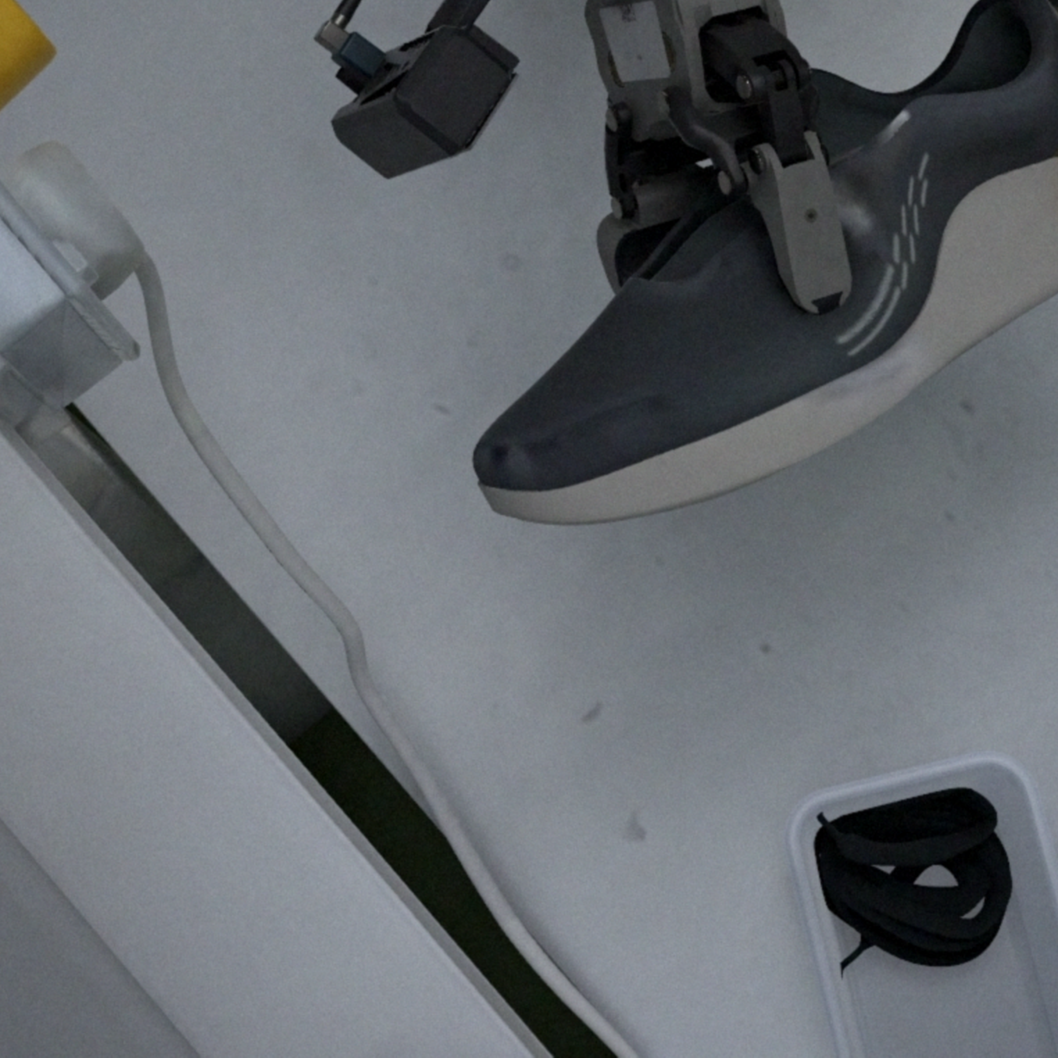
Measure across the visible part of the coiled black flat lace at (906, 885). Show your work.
Actual size ≈ 7.3 cm
Edges: (824, 901), (1009, 866)
Size in the image = √((1009 − 824)² + (901 − 866)²) = 188 px
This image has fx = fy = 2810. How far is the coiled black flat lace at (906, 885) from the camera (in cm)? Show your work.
Depth = focal length × actual size ÷ size in the image = 2810 × 7.3 ÷ 188 = 109.1 cm
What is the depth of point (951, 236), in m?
0.923
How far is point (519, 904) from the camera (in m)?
1.107
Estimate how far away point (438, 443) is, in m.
1.138
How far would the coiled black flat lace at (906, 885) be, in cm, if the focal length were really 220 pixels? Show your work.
Depth = focal length × actual size ÷ size in the image = 220 × 7.3 ÷ 188 = 8.5 cm
